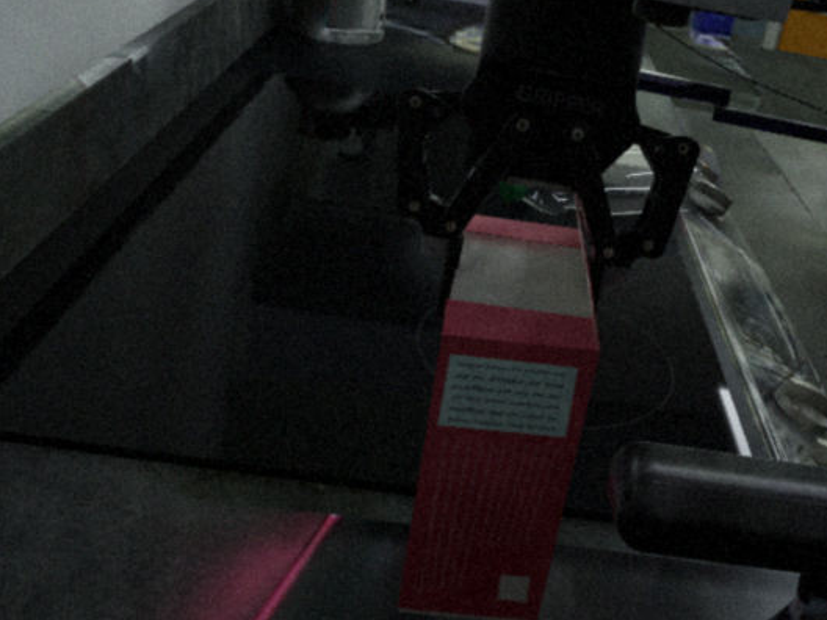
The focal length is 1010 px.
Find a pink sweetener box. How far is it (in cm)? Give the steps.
Location: (484, 533)
Endpoints: (476, 618), (539, 224)
Size in the image = sqrt((539 - 476)^2 + (618 - 224)^2) = 399 px
Actual size: about 18.9 cm
Distance = focal length * actual size / size in the image = 1010 * 18.9 / 399 = 47.8 cm
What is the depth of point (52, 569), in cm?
51.3
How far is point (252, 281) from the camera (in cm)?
81.2
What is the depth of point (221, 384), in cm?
67.5
